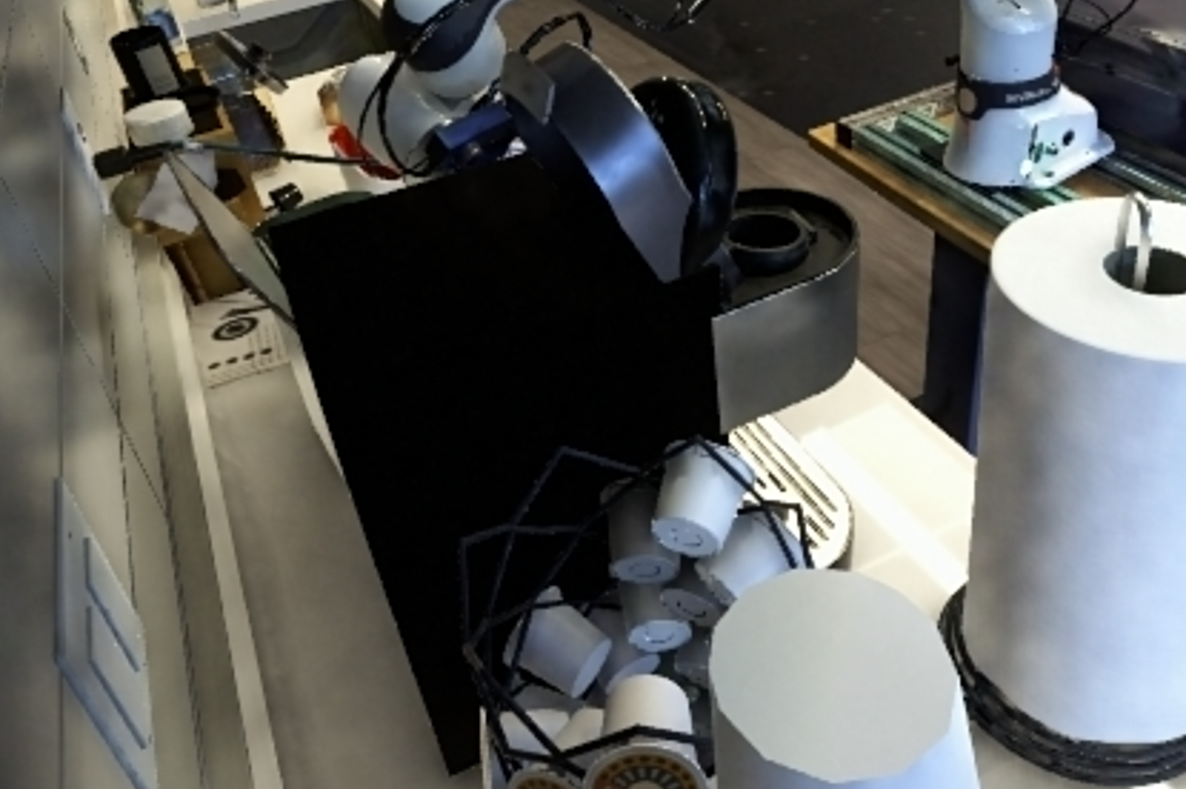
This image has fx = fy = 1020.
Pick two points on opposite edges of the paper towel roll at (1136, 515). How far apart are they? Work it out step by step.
Actual size ≈ 31.2 cm
Edge pixels: (1120, 743), (1160, 200)
Apparent size = √((1160 − 1120)² + (743 − 200)²) = 544 px
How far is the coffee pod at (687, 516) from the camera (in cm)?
55.5
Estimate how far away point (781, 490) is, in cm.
79.0
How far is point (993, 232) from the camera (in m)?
1.324
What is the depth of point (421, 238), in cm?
62.4
